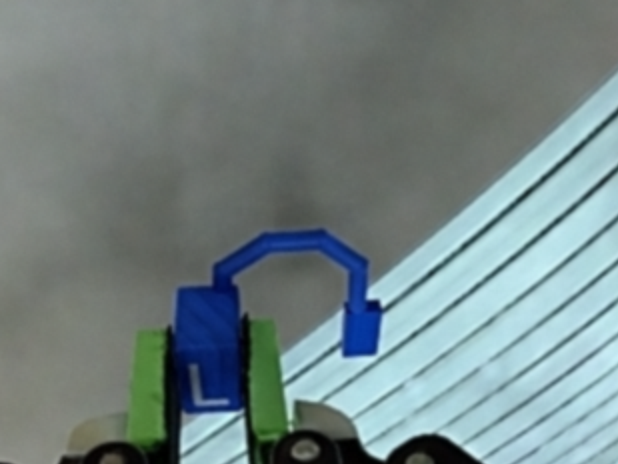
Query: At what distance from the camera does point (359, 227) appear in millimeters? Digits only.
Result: 188
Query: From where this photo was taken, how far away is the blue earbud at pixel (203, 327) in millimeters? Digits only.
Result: 152
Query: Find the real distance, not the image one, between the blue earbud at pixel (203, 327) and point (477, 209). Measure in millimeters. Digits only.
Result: 250
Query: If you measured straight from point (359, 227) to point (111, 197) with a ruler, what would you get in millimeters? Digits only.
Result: 65
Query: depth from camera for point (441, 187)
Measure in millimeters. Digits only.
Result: 184
